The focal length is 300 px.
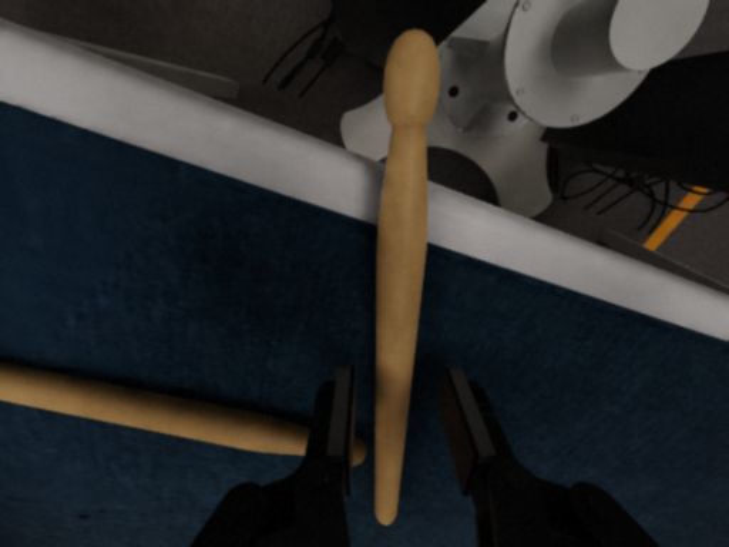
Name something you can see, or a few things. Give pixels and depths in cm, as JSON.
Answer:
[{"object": "wooden stick", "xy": [397, 224], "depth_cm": 8.9}]

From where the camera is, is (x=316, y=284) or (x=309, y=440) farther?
(x=316, y=284)

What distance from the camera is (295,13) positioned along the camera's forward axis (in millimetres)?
639

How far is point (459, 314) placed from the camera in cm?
12.4

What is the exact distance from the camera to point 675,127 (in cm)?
42.6

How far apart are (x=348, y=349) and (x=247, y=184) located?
78 mm

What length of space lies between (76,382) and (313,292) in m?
0.12

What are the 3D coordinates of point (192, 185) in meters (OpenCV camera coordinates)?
(-0.057, -0.029, 0.100)

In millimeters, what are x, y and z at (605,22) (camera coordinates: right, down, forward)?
(245, -255, 306)

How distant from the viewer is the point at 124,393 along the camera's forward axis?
137 mm

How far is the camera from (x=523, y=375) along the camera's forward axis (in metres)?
0.14

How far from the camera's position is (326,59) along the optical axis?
653mm

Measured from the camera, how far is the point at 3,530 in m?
0.21

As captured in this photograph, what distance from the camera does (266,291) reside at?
0.12 m

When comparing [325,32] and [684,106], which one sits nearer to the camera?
[684,106]

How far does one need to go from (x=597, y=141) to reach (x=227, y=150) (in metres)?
0.69

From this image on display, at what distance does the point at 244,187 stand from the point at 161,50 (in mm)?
842

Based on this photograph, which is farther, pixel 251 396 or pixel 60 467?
pixel 60 467
